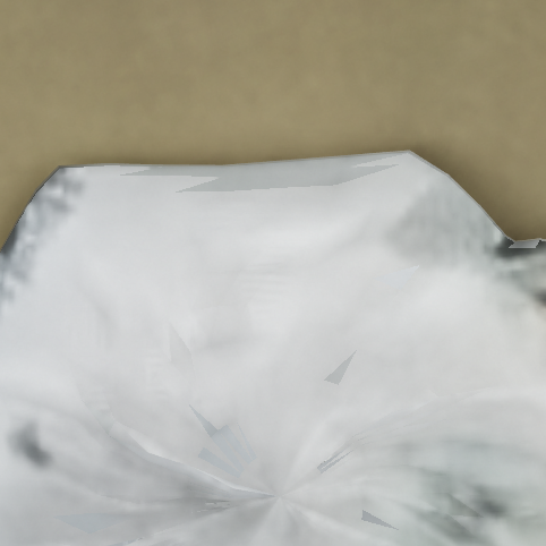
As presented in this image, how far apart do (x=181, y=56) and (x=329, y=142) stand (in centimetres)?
2.6

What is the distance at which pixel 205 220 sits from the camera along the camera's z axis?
145 millimetres

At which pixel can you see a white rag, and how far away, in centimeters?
(304, 348), 14.2 centimeters

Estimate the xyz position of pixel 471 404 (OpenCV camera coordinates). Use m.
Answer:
(0.026, 0.017, 0.131)

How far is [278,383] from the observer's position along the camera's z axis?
0.463 ft

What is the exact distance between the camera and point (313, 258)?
14.5cm

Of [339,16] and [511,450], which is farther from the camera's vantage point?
[339,16]

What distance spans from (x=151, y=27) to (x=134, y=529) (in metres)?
0.07

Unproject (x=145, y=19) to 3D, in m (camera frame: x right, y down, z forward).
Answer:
(-0.019, -0.039, 0.157)

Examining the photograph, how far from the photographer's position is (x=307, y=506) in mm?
134

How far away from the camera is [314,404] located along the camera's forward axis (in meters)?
0.14

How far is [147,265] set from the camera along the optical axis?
143 mm

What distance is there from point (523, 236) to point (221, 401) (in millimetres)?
53

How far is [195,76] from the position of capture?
6.18 inches

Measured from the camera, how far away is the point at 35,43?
0.16 meters

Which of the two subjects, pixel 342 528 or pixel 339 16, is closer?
pixel 342 528

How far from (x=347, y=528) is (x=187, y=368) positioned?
0.100 ft
